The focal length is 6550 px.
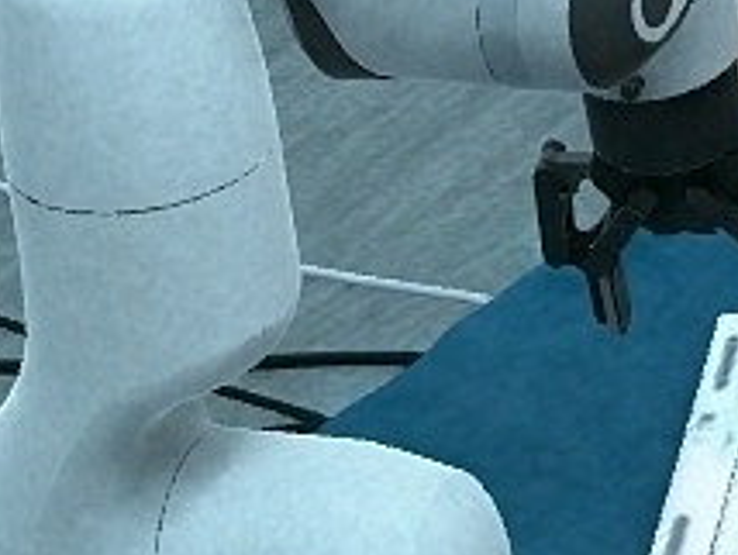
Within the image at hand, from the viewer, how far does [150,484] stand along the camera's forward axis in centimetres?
266.6

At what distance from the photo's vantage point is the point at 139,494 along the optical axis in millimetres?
2663

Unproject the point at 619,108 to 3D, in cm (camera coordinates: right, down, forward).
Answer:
(11.7, -7.9, 307.3)

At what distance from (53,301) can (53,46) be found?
0.383 ft

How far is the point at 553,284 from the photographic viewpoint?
134.48 inches

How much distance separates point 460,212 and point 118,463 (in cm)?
206.6

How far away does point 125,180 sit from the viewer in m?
2.56

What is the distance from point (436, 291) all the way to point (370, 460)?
6.444ft

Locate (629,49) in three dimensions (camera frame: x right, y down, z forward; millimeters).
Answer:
(117, -102, 2942)

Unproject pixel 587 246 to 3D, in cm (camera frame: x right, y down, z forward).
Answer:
(10.6, -1.5, 316.8)

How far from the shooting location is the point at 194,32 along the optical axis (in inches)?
100.33

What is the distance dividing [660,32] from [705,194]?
0.568 feet

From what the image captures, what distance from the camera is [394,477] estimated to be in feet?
8.68

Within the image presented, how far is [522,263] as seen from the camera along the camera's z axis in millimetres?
4638

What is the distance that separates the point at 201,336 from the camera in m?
2.60

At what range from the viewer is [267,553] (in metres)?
2.64

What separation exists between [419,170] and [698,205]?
1.64 metres
